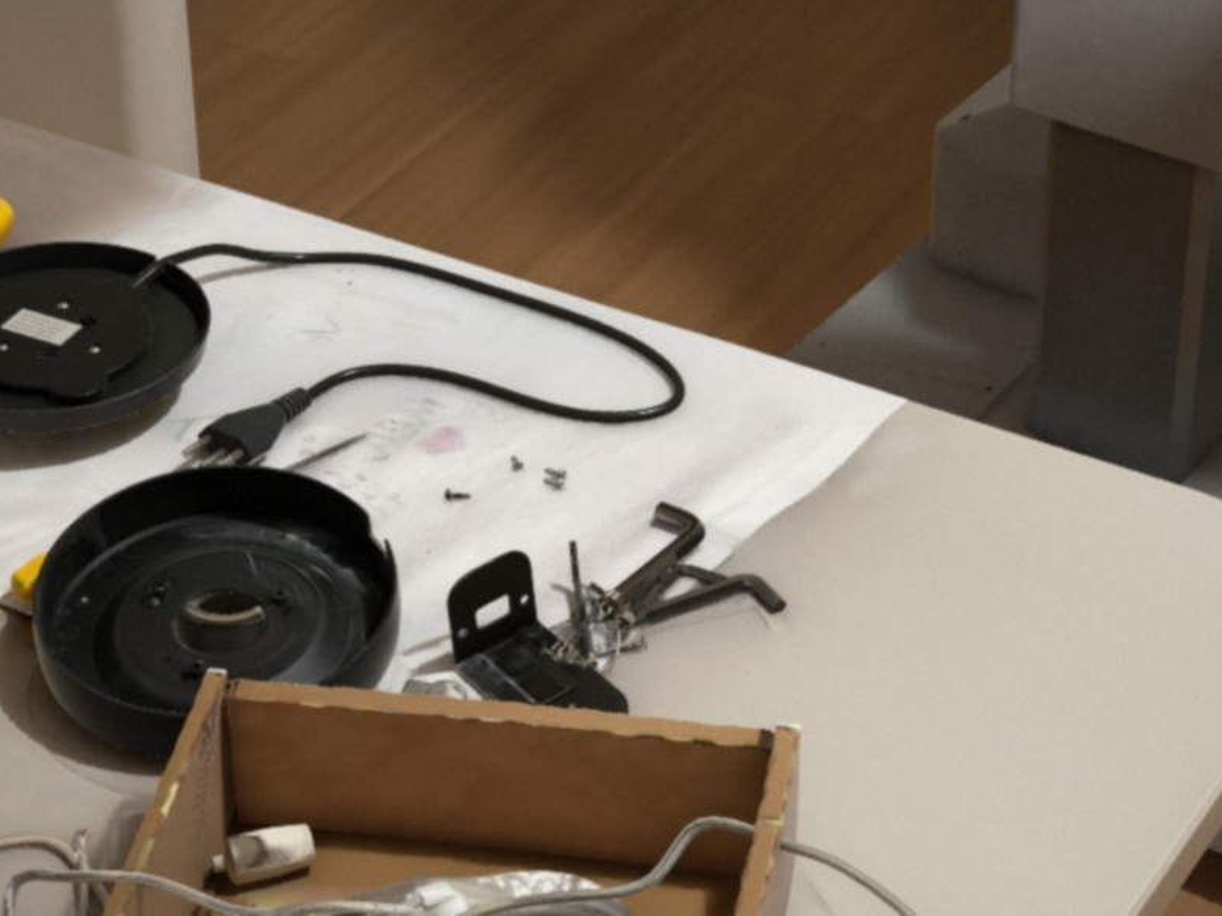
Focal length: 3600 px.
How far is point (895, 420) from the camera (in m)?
1.67
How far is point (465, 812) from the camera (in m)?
1.41
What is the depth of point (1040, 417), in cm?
250.9
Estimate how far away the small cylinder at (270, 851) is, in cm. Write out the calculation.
Physical span: about 4.0 cm
Endpoints: (212, 865), (313, 842)
Apparent span = sqrt((313 - 212)^2 + (865 - 842)^2) = 104 px
Distance from the camera = focal length * physical span / apparent span = 3600 * 4.0 / 104 = 138.5 cm
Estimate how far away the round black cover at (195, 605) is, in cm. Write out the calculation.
Physical span: about 15.9 cm
Endpoints: (39, 659), (388, 539)
Apparent span = sqrt((388 - 39)^2 + (659 - 539)^2) = 369 px
Distance from the camera = focal length * physical span / apparent span = 3600 * 15.9 / 369 = 155.1 cm
